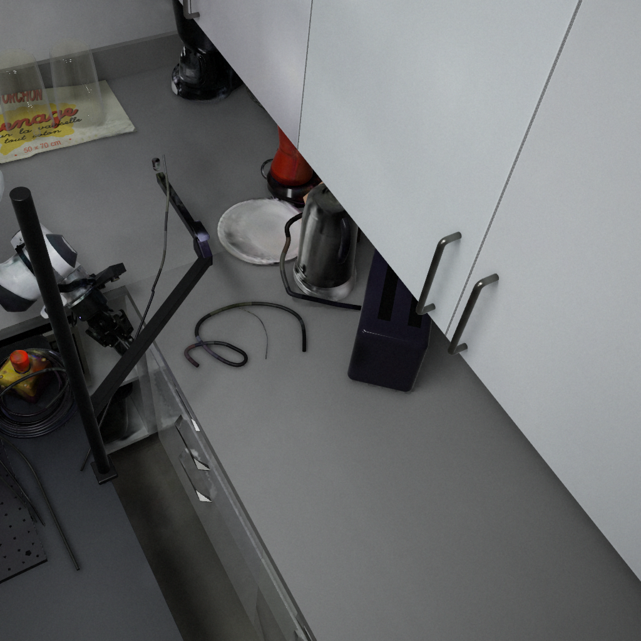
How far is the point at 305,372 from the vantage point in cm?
170.7

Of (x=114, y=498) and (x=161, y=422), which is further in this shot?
(x=161, y=422)

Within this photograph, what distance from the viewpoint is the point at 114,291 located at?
5.904 feet

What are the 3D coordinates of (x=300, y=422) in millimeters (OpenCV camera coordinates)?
(-43, 223, 1628)

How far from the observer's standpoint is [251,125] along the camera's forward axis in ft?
7.240

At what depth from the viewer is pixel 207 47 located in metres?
2.105

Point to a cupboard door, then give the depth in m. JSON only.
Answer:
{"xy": [385, 131], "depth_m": 1.129}

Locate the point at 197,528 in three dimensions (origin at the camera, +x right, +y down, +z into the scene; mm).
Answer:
(-395, 669, 2399)

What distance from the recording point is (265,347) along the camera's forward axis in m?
1.738

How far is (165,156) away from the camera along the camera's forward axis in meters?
2.091

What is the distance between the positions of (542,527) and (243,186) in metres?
1.158

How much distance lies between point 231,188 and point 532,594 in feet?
4.121

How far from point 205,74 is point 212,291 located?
71.8 cm

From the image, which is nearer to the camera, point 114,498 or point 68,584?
point 68,584

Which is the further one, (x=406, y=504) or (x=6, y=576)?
(x=406, y=504)

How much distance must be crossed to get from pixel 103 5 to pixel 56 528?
57.52 inches

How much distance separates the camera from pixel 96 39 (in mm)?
2167

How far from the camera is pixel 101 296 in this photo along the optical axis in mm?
1632

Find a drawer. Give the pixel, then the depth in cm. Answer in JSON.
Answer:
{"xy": [286, 624], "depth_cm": 168.6}
